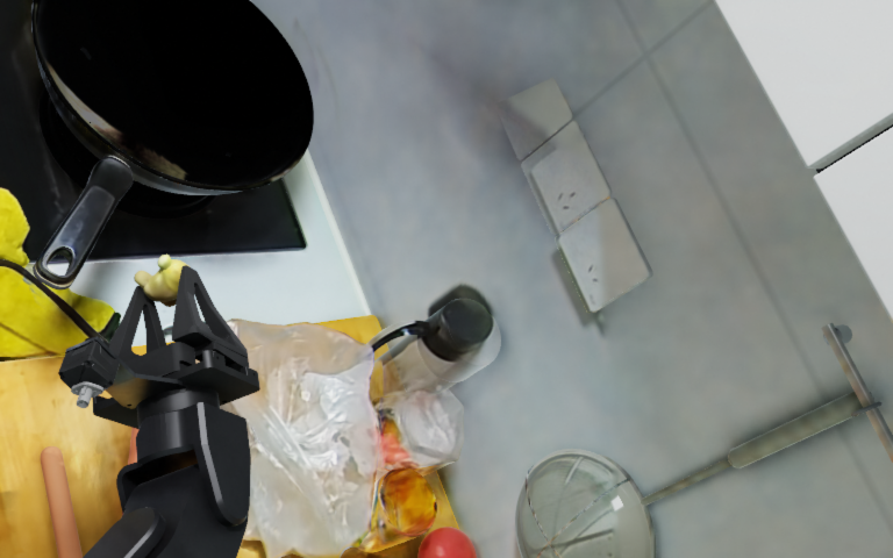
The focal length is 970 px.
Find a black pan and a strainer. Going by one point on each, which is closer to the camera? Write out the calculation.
Black pan: at (131, 98), depth ≈ 108.7 cm
Strainer: at (577, 491), depth ≈ 95.8 cm
Comparison: 95.8 < 108.7
Answer: strainer
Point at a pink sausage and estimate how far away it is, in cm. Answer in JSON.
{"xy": [57, 487], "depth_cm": 84.8}
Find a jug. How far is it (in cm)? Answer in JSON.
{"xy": [401, 359], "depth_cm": 106.9}
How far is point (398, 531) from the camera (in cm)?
96.8
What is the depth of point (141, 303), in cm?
73.1
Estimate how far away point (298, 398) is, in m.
0.978
